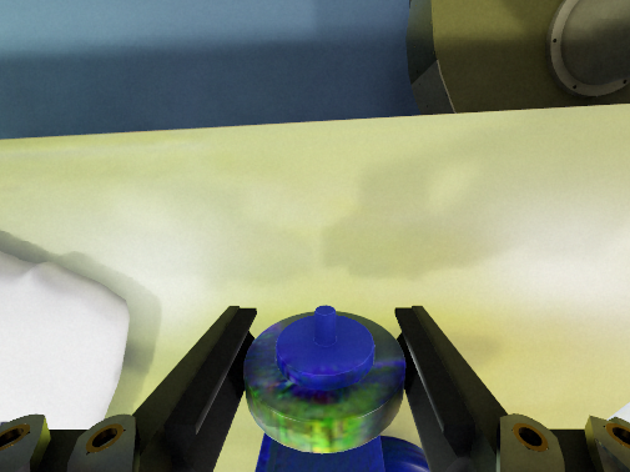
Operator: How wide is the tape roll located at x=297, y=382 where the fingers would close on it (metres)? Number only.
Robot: 0.054
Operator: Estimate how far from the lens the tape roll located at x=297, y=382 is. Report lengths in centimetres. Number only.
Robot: 8.8
